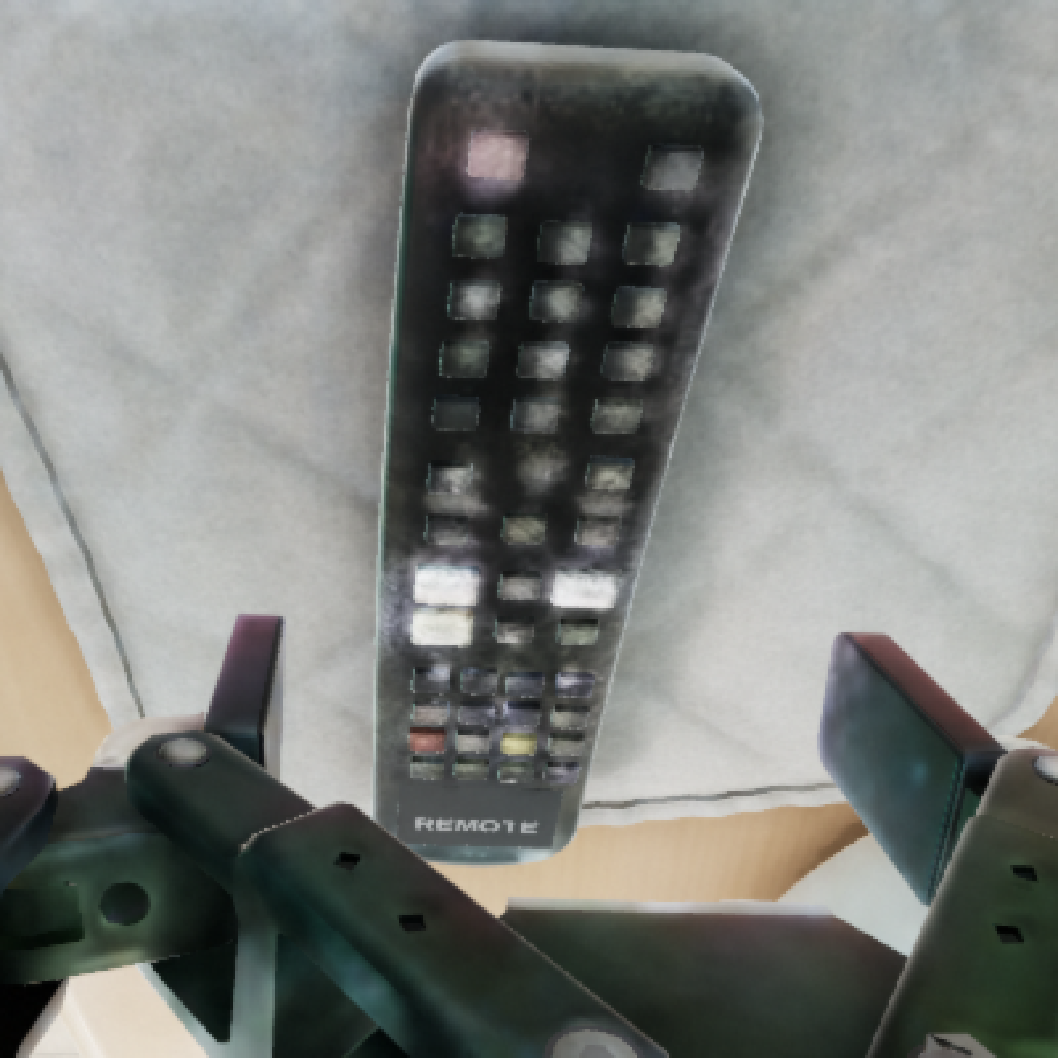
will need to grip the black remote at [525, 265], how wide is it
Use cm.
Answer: 4 cm.
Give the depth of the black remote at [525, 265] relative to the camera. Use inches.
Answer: 6 in.
